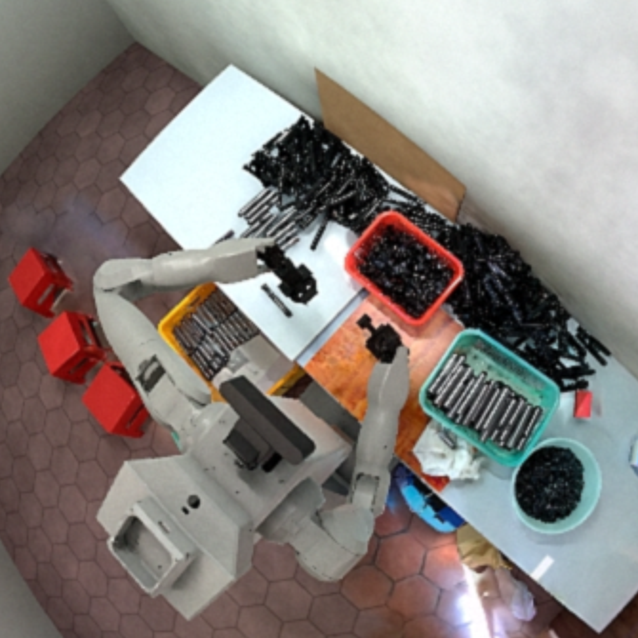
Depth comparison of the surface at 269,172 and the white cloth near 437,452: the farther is the surface at 269,172.
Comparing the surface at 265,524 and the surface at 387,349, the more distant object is the surface at 387,349.
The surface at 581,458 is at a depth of 1.26 m.
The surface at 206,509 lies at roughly 0.69 m from the camera.
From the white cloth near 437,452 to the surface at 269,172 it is 1.16 m.
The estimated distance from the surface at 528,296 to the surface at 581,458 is 0.56 m.
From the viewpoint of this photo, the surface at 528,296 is 1.38 m away.
